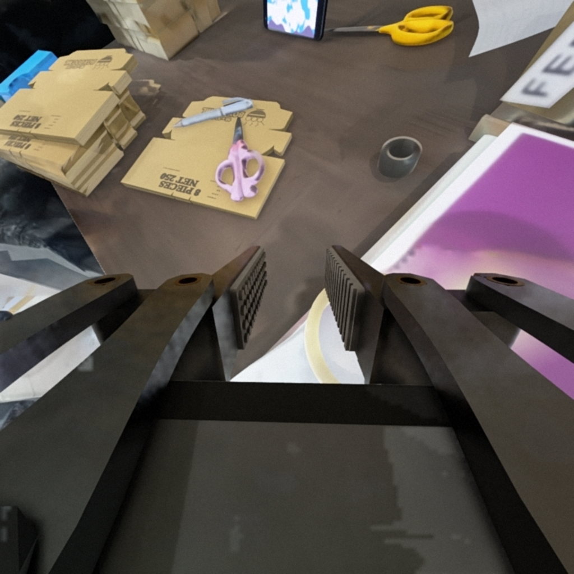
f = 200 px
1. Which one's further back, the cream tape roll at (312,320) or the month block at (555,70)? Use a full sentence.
In terms of distance to the camera, between the cream tape roll at (312,320) and the month block at (555,70) the larger belongs to the month block.
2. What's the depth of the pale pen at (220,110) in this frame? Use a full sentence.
The pale pen at (220,110) lies at roughly 34.3 centimeters from the camera.
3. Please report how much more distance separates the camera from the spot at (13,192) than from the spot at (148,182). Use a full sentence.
The depth gap between the spot at (148,182) and the farther spot at (13,192) is 35.4 centimeters.
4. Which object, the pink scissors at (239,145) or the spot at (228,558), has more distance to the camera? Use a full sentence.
Of the pink scissors at (239,145) and the spot at (228,558), the one farther from the camera is the pink scissors at (239,145).
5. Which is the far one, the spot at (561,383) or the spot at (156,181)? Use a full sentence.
In this photo, of the spot at (561,383) and the spot at (156,181), the more distant one is the spot at (156,181).
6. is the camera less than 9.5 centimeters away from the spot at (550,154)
no
